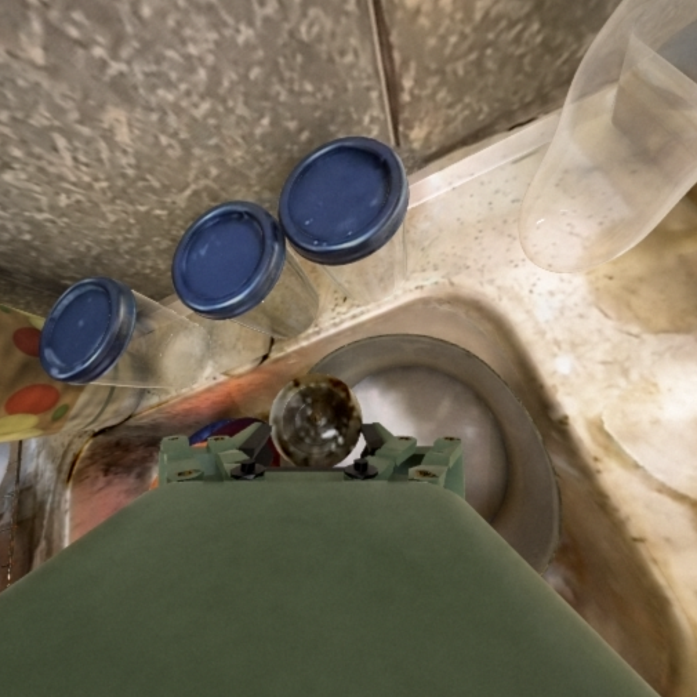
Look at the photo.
Seen from the wrist camera, the clear jar at [156, 362] sits off the gripper axis vertically, at 4.6 centimeters up.
The off-center distance of the clear jar at [156, 362] from the gripper centerline is 13.4 centimeters left.
Depth-wise, along the approach, the clear jar at [156, 362] lies in front of the fingers by 5.7 centimeters.
